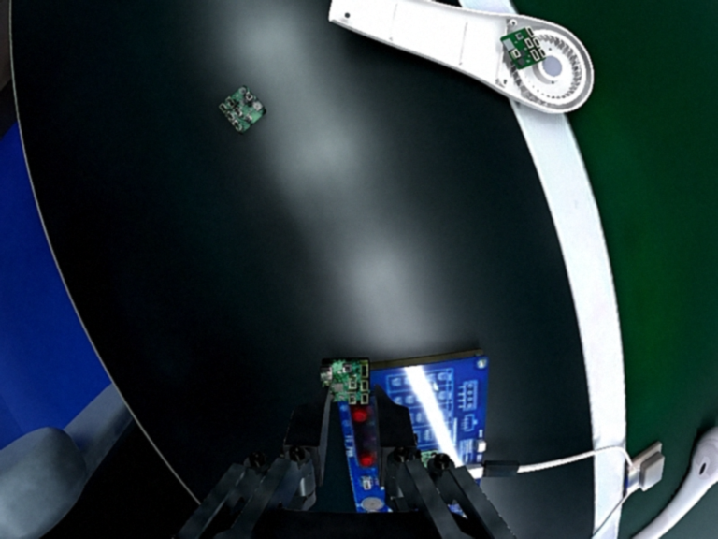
How far must I translate sideways so my jaws align with the green circuit module near (520, 40)? Use mm.

104mm right

Going by the picture from the wrist, should the gripper shift up or shift down to point at the green circuit module near (520, 40)?

up

Distance and direction, both horizontal and vertical, from the gripper's aim to the small stacked box near (648, 457)? Use mm.

311mm right, 154mm down

